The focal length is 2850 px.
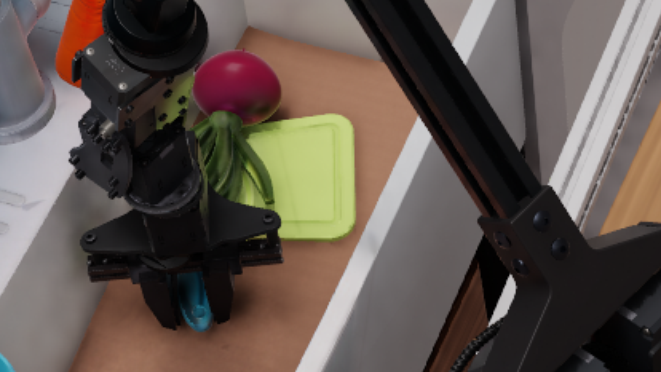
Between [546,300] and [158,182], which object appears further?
[158,182]

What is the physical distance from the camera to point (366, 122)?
60.29 inches

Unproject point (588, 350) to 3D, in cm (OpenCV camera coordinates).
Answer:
(10.5, 6.7, 116.2)

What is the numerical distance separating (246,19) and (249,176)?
115 mm

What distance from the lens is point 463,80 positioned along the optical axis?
1.09 m

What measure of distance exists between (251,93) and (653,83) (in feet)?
1.29

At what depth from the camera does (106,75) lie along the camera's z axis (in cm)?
124.8

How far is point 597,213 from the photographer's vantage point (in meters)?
1.75

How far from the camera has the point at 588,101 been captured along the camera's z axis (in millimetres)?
1396

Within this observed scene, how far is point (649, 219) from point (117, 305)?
0.935ft

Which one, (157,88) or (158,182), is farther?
(158,182)

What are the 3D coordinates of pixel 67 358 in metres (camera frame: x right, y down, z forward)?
(-0.135, 0.089, 1.459)

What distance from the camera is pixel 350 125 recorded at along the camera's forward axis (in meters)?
1.52

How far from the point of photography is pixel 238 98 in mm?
1504

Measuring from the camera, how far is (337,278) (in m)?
1.47

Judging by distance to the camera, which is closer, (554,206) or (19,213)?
(554,206)

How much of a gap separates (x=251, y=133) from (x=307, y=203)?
2.34 inches
